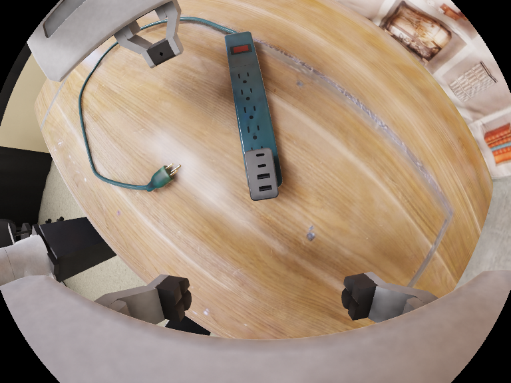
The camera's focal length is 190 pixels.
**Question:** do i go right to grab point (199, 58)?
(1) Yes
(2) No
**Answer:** 2

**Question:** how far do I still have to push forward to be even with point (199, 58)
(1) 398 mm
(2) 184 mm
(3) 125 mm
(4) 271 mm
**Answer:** 2

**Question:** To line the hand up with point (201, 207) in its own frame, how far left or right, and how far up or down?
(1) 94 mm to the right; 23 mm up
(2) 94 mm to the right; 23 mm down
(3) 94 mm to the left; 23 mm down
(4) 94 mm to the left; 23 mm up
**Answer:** 4

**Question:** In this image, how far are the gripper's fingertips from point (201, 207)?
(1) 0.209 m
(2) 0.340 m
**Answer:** 1

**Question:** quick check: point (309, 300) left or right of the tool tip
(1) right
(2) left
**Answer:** 1

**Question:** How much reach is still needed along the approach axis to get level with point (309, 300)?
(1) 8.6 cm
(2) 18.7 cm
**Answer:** 2

